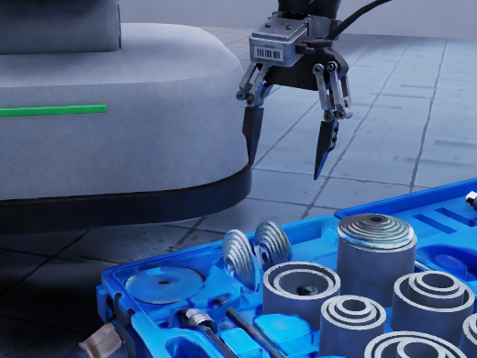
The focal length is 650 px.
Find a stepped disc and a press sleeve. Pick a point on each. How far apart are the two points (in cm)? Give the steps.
Stepped disc: pixel (398, 233), depth ≈ 72.3 cm
Press sleeve: pixel (331, 313), depth ≈ 62.5 cm
Offset in the image plane ≈ 11.3 cm
Depth offset = 72.3 − 62.5 = 9.8 cm
Total distance = √(offset in the image plane² + depth offset²) = √(11.3² + 9.8²) = 15.0 cm
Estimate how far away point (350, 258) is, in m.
0.73
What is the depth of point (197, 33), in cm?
114.6
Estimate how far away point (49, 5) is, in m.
0.90
